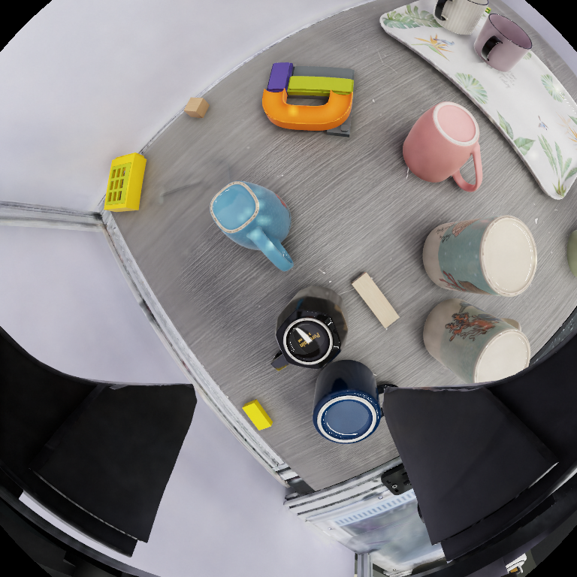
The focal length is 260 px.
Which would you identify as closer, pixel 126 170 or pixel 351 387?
pixel 351 387

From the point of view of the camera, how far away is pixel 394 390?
0.094 meters

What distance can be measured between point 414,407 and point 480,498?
0.043 metres

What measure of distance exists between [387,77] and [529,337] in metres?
0.478

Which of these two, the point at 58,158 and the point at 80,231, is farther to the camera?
the point at 80,231

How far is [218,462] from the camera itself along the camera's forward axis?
37.1 cm

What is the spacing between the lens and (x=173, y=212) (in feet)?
1.223

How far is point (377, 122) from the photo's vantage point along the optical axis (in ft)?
0.988

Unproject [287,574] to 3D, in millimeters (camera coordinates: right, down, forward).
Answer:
(-2, 512, 253)

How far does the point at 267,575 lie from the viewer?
0.761 feet

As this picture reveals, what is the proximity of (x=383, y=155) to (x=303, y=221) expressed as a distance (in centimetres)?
14.9

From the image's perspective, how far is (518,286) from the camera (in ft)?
0.561

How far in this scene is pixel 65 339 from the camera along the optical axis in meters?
0.271

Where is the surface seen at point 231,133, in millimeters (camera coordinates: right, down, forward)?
(-89, -241, 342)

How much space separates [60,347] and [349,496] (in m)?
0.554

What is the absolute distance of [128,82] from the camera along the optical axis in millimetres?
246

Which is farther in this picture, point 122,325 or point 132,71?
point 122,325

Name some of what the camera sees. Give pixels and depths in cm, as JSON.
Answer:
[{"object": "black mug", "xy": [317, 335], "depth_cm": 24.0}, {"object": "green rectangular block", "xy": [318, 84], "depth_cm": 28.6}, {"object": "dark blue mug", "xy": [348, 423], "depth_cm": 27.1}, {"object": "small brown wooden block", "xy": [200, 107], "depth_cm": 32.7}, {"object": "pink mug", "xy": [438, 155], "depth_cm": 22.6}]
